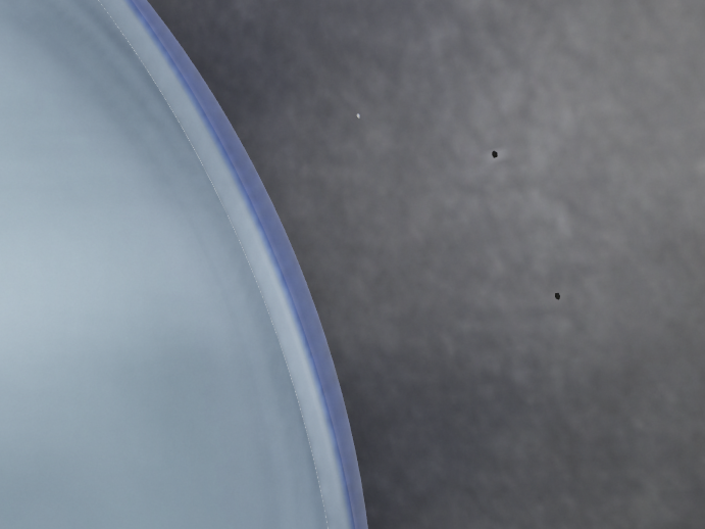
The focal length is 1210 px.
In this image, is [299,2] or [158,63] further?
[299,2]

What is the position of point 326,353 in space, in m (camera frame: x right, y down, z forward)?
(-0.003, 0.009, 0.120)

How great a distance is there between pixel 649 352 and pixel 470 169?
0.111ft

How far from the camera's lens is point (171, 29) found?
0.18 meters

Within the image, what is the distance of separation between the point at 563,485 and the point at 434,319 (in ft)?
0.10

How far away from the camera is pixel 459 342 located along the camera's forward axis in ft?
0.56

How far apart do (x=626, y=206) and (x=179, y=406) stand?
6.3 cm

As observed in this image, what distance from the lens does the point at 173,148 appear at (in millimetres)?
141

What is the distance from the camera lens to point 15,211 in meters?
0.16

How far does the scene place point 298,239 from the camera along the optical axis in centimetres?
18.0

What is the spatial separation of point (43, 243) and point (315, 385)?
0.06 meters

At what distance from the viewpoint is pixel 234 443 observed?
0.15 metres

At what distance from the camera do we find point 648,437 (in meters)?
0.16

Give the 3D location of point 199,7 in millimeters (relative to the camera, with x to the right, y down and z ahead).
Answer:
(-23, -38, 179)

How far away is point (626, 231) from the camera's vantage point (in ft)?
0.52

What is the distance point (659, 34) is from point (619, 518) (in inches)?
2.55

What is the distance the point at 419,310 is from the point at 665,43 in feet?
0.16

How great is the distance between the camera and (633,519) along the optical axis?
0.17 m

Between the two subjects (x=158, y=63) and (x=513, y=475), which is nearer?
(x=158, y=63)

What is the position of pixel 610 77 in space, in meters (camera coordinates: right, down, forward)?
(0.032, -0.023, 0.153)
